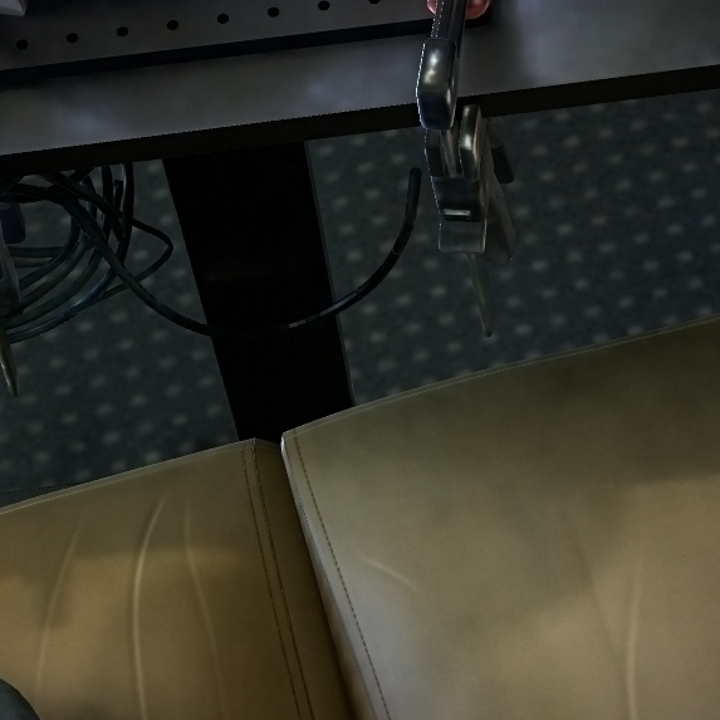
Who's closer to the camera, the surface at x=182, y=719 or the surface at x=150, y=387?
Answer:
the surface at x=182, y=719
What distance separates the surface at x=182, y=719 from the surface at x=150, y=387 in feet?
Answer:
2.2 feet
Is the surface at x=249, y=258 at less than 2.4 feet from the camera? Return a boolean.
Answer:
false
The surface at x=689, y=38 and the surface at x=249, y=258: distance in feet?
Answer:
1.2 feet
